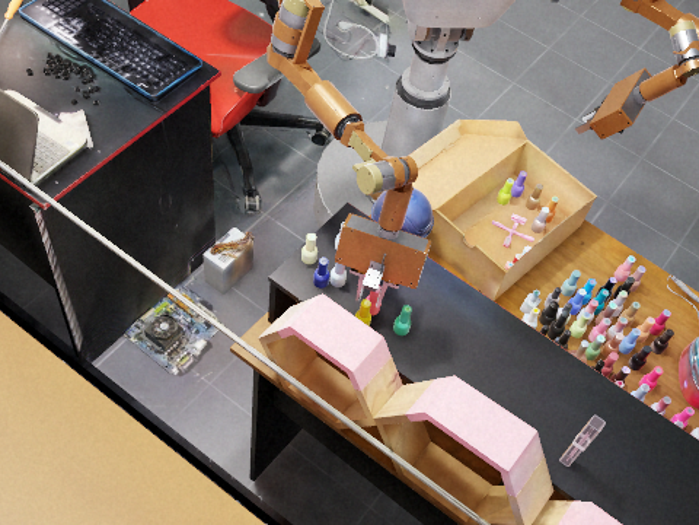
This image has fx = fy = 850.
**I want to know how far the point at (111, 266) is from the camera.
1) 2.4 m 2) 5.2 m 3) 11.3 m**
1

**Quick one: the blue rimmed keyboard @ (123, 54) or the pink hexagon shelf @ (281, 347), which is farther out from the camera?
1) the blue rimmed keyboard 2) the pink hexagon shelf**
1

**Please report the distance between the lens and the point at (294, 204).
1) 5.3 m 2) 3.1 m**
2

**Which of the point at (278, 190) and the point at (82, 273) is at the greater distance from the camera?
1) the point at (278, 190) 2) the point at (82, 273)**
1

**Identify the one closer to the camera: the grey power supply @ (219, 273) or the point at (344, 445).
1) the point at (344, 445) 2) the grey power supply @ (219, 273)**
1

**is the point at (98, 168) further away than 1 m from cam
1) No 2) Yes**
2

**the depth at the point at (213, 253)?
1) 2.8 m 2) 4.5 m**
1

